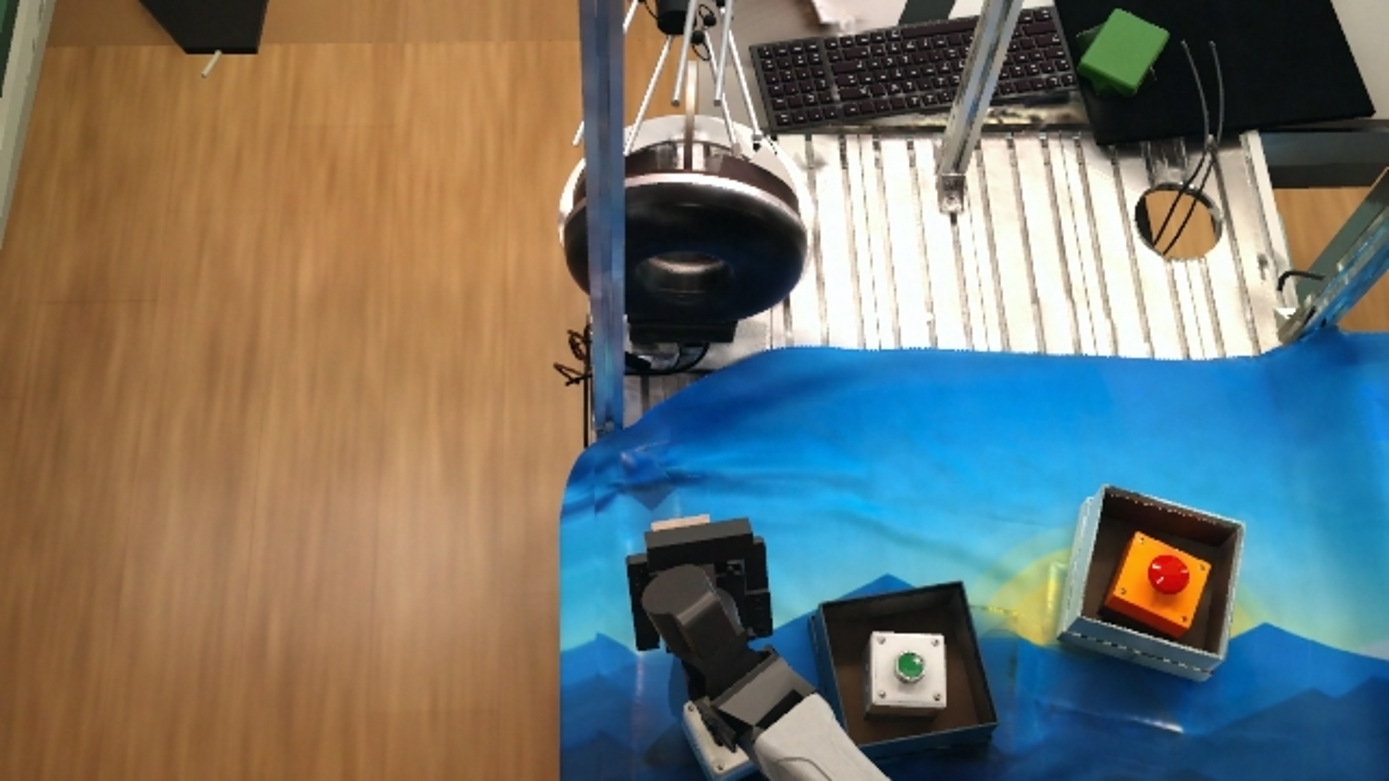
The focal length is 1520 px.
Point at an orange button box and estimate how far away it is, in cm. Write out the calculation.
Pixel: (1166, 591)
Endpoints: (1111, 571), (1195, 607)
Apparent size = √((1195 - 1111)² + (607 - 571)²) = 91 px
Actual size ≈ 9.2 cm
Depth = focal length · actual size / apparent size = 1520 · 9.2 / 91 = 153.7 cm
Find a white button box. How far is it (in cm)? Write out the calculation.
Pixel: (919, 677)
Endpoints: (903, 633), (903, 722)
Apparent size = 722 - 633 = 89 px
Actual size ≈ 9.0 cm
Depth = focal length · actual size / apparent size = 1520 · 9.0 / 89 = 153.7 cm
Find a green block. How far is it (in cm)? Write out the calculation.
Pixel: (1107, 48)
Endpoints: (1078, 42), (1152, 64)
Apparent size = √((1152 - 1078)² + (64 - 42)²) = 77 px
Actual size ≈ 9.2 cm
Depth = focal length · actual size / apparent size = 1520 · 9.2 / 77 = 181.6 cm
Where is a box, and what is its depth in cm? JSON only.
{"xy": [1077, 545], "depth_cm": 155.3}
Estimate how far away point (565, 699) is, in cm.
150.2
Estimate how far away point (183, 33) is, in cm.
270.5
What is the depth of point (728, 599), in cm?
132.4
